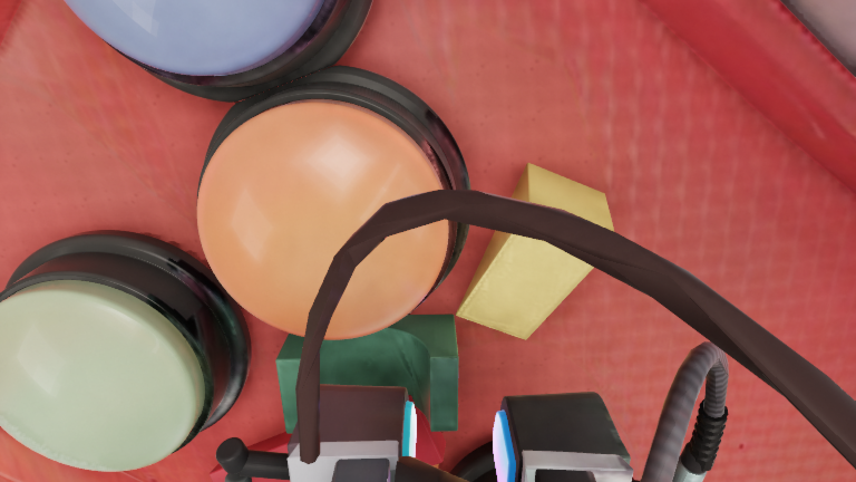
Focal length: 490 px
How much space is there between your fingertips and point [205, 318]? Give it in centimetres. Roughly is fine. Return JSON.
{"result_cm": 9}
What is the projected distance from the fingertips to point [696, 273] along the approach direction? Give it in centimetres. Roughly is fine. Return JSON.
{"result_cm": 4}
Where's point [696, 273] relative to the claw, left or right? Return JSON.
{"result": "right"}
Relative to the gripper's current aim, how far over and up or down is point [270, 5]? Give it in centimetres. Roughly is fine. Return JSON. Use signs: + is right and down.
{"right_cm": -4, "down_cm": -11}
